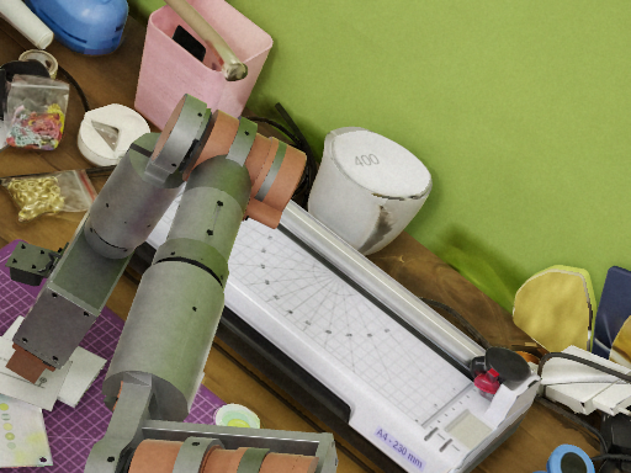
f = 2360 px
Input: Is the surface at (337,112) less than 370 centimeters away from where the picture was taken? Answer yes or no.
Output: Yes
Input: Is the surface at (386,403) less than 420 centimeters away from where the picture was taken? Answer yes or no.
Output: Yes
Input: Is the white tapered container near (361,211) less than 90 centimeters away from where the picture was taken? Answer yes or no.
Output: No
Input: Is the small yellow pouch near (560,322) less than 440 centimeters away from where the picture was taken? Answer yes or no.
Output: Yes
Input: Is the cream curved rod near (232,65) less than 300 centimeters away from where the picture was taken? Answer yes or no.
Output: Yes
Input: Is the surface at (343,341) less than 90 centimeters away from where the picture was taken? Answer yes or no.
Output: No
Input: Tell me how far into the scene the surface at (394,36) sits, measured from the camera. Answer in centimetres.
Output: It's 202 centimeters away.
